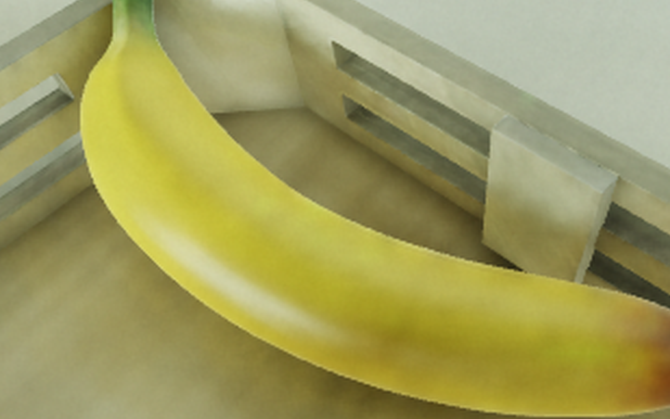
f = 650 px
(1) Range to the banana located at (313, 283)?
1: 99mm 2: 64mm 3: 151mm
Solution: 3
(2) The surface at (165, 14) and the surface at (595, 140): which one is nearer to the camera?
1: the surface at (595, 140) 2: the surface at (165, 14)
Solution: 1
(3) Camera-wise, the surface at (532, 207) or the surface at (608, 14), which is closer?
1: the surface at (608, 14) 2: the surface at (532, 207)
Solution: 2
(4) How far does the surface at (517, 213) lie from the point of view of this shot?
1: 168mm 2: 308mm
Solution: 1
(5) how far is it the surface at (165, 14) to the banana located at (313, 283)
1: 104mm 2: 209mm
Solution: 1
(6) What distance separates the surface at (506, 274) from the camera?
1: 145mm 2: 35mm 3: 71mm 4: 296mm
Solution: 1
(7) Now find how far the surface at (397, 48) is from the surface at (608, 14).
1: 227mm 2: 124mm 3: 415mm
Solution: 2
